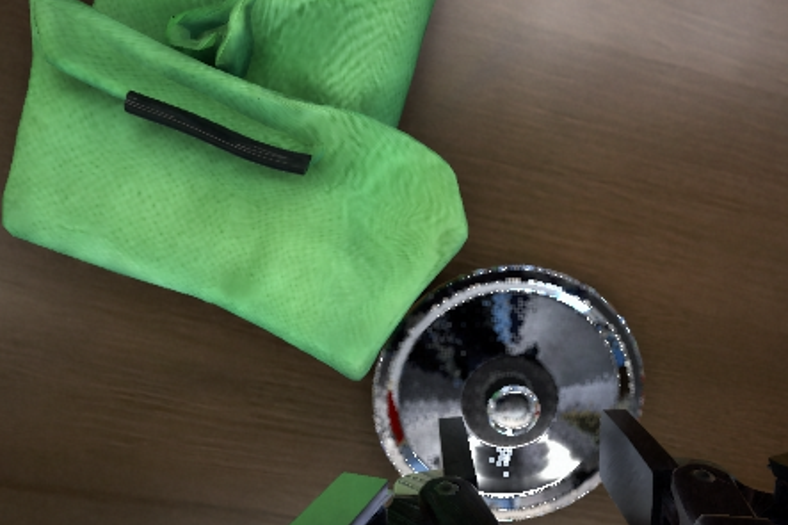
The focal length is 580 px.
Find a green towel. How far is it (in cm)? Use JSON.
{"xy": [305, 214], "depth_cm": 17.1}
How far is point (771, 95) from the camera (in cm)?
18.9
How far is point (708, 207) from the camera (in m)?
0.198
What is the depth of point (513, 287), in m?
0.201
